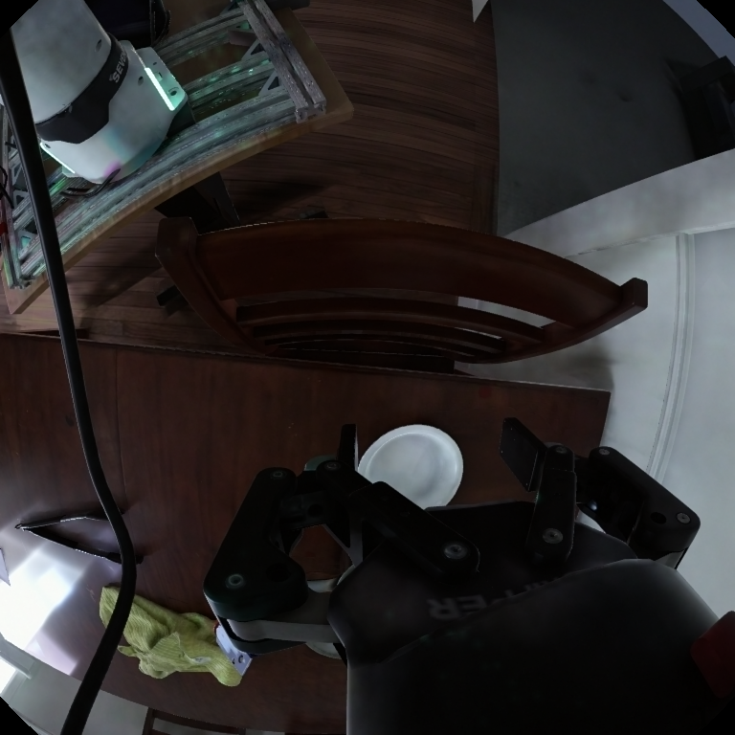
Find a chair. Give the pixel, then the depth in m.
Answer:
[255,271], 0.236 m

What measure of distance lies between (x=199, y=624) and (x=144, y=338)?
0.986m

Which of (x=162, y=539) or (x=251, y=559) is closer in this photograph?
(x=251, y=559)

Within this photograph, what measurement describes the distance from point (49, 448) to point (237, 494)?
33.6cm

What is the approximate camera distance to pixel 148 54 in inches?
9.69

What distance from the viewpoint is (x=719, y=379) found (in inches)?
10.95

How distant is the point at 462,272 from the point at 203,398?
329 mm

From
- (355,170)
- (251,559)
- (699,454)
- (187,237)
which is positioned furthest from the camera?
(355,170)

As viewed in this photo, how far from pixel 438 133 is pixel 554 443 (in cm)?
137.5

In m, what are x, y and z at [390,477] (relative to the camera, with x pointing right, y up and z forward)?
(0.031, -0.144, 0.429)

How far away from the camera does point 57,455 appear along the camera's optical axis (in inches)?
14.24

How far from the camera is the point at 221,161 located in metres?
0.342

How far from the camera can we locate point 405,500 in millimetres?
88

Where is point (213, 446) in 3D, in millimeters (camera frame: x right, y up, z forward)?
(-196, -101, 396)

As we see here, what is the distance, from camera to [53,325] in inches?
38.25

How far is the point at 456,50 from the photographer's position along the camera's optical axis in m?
1.047

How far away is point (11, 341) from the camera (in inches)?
12.88

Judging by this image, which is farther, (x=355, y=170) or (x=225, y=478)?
(x=355, y=170)
